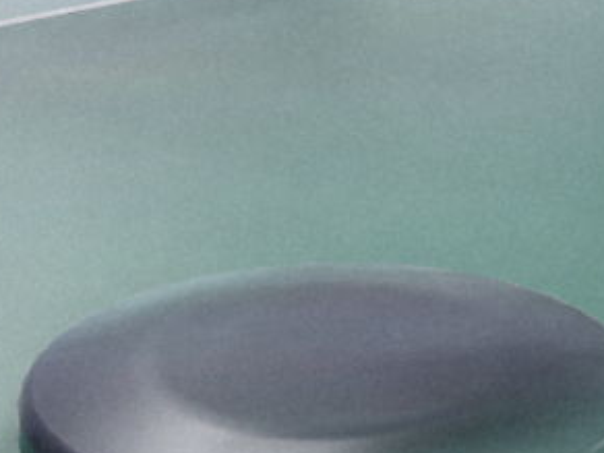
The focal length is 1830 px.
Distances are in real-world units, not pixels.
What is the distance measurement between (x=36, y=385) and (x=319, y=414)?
3.4 centimetres

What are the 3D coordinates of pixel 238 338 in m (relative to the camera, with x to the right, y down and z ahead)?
(-0.007, 0.013, 0.209)

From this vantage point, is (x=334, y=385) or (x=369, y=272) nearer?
(x=334, y=385)

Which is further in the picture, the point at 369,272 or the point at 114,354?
the point at 369,272

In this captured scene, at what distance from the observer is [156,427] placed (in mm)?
189

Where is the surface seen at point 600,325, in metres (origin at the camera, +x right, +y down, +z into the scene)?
(0.035, 0.012, 0.215)

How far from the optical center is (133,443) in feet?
0.61

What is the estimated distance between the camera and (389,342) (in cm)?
20.7

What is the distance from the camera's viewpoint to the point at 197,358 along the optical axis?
0.669ft

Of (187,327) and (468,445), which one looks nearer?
(468,445)

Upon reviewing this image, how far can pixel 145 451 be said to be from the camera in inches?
7.28

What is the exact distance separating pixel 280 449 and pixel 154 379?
0.02 m

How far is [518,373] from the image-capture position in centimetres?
19.8

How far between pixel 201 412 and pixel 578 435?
39 mm

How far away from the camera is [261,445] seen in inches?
7.23

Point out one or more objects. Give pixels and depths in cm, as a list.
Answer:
- dark round cap [203,387]: 19.7 cm

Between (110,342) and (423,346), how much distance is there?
0.04 m

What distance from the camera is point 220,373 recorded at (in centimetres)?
20.0
